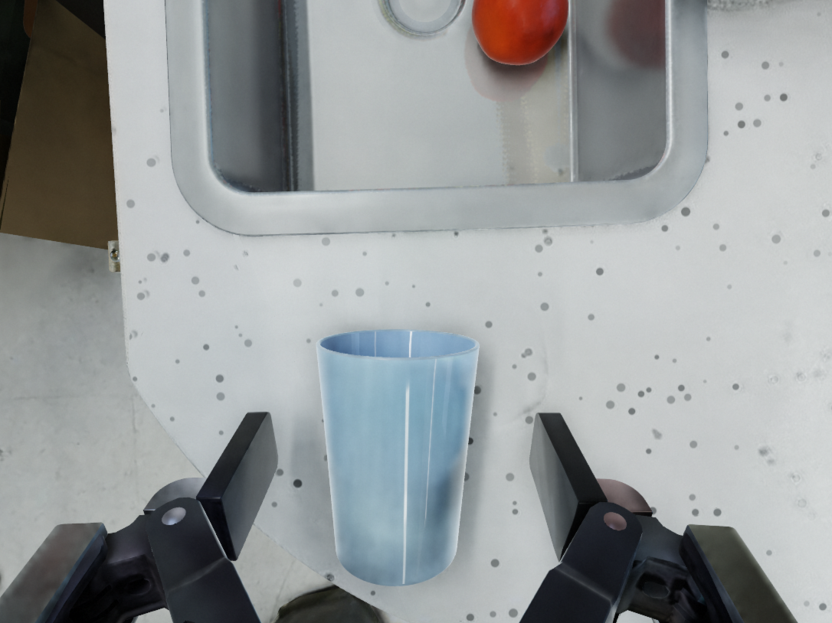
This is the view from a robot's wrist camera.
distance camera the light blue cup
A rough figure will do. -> 12cm
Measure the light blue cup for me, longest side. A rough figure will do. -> 8cm
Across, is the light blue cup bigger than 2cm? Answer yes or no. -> Yes
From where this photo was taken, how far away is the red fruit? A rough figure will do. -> 19cm
